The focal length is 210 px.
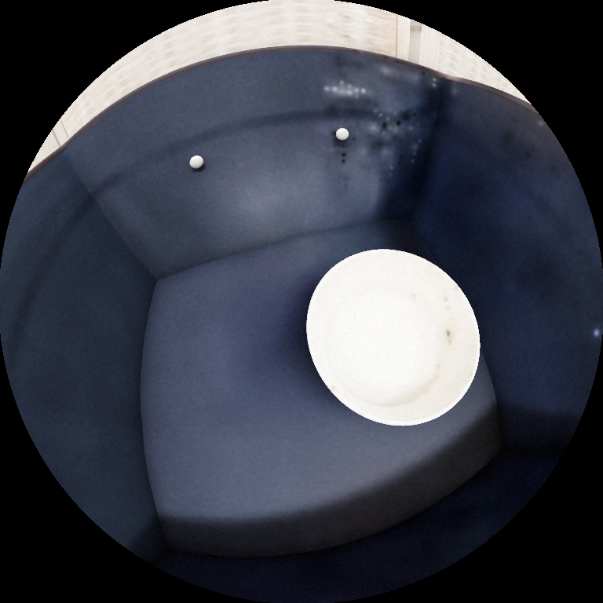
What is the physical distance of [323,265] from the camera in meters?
0.193

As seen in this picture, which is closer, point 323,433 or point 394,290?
point 323,433

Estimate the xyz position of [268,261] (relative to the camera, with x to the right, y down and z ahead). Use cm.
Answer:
(-3.2, -4.0, 20.0)

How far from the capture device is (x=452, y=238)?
155mm

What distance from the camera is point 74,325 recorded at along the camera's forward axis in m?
0.082

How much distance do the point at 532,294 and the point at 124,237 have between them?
33.7 centimetres

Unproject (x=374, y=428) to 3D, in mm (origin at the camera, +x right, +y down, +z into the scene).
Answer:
(50, 88, 120)

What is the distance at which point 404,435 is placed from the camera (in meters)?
0.114

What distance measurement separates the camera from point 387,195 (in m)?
0.192

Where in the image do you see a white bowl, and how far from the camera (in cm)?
(363,340), 14.8 cm

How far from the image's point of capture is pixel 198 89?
0.072 m

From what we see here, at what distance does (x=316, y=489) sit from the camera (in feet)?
0.329

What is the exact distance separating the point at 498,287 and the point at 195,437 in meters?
0.259

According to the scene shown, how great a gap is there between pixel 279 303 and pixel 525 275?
0.197 metres

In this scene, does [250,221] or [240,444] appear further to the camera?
[250,221]

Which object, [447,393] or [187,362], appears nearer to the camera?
[447,393]

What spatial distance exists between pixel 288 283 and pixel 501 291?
0.183 meters

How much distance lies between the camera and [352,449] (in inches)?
4.48
